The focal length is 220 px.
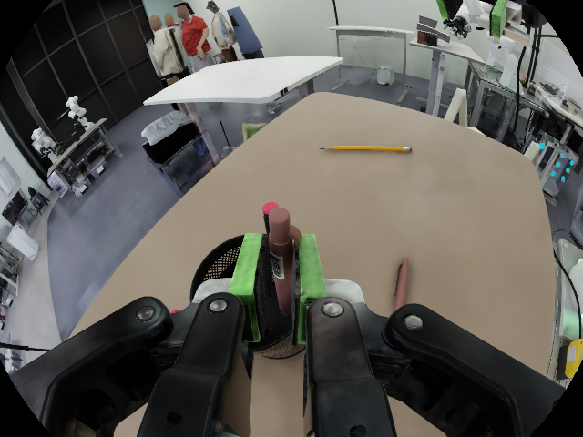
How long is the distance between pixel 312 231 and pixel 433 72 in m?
1.864

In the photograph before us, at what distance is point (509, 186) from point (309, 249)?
0.420 metres

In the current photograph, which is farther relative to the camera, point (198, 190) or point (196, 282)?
point (198, 190)

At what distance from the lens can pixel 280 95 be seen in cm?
64.1

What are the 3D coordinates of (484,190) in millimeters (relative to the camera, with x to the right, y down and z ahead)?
(306, -44, 259)

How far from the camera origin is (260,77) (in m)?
0.785

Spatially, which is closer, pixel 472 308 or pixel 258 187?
pixel 472 308

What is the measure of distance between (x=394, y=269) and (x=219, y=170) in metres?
0.321

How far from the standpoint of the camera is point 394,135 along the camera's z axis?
1.213 ft

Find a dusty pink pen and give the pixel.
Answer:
(279, 243)

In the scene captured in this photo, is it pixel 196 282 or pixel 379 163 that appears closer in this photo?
pixel 196 282

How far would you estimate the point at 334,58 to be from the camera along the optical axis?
2.873ft

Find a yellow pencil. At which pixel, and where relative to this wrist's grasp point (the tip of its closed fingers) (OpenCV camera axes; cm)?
(347,148), offset (9.8, -13.3, 25.9)

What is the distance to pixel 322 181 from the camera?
0.320 metres

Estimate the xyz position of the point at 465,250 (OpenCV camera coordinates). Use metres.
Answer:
(0.214, 0.040, 0.213)

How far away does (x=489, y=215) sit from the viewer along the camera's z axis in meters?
0.233

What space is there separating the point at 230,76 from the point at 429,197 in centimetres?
106.7

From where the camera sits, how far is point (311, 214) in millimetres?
286

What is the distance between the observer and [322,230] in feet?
0.879
